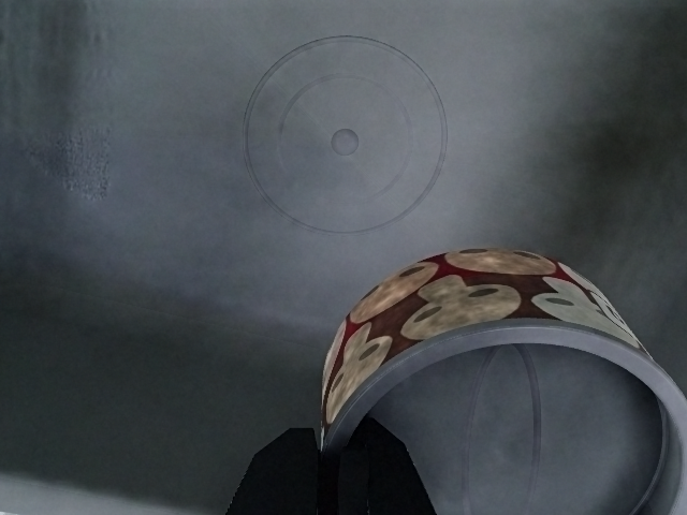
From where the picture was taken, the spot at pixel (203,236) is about 0.22 m away.
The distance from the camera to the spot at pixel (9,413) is 0.18 m.
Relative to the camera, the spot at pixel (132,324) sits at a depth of 0.22 m.
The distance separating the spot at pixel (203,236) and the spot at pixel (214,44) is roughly 0.06 m.
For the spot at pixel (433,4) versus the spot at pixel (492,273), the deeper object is the spot at pixel (433,4).
